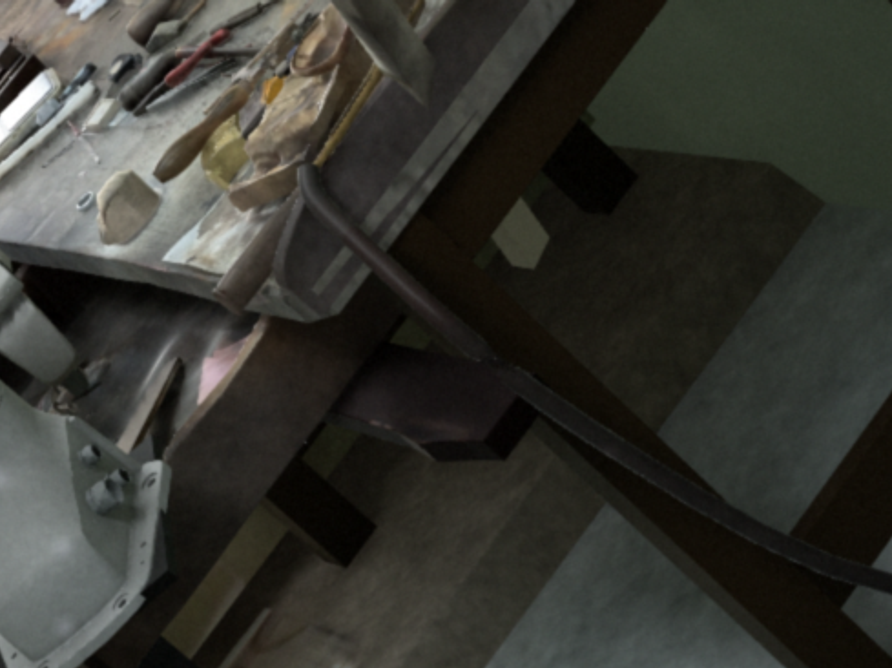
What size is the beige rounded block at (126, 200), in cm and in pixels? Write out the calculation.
True size ≈ 5.8 cm
Opposite edges: (98, 229), (145, 182)
Apparent size = √((145 − 98)² + (229 − 182)²) = 66 px
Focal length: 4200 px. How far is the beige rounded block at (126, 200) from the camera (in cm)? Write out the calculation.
Distance = focal length × true size ÷ apparent size = 4200 × 5.8 ÷ 66 = 369.1 cm
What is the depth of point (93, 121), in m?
3.75
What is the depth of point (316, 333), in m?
3.37
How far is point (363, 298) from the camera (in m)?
3.39
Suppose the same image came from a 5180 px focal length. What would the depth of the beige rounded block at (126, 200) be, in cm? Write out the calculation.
Distance = focal length × true size ÷ apparent size = 5180 × 5.8 ÷ 66 = 455.2 cm
